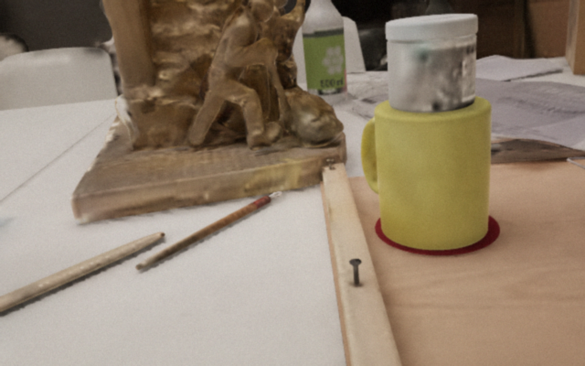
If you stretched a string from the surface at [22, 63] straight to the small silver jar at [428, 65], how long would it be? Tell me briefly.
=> Roughly 1644 mm in a straight line.
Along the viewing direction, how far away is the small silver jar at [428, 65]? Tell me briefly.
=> Close to 334 mm.
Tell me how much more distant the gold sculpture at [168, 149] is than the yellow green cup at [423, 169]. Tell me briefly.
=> Close to 251 mm.
